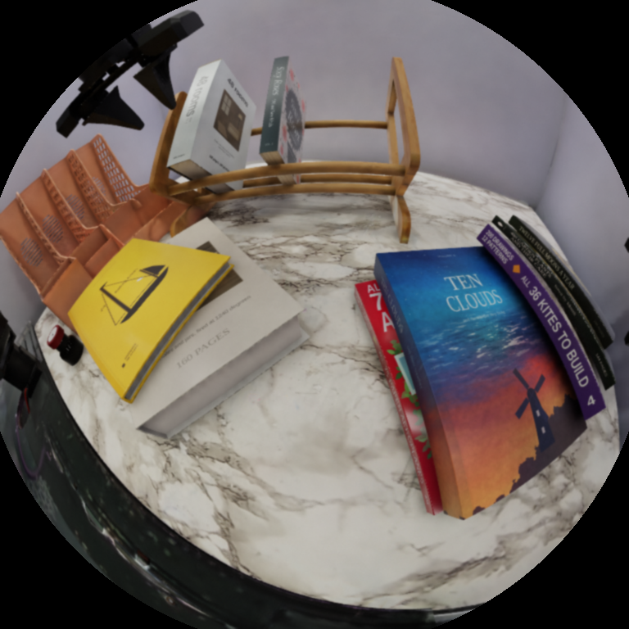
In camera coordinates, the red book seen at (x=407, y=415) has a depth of 14 cm.
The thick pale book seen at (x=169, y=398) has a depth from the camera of 13 cm.
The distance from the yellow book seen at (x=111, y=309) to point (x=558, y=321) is 39 cm.
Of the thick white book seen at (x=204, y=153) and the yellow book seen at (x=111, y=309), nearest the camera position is the yellow book.
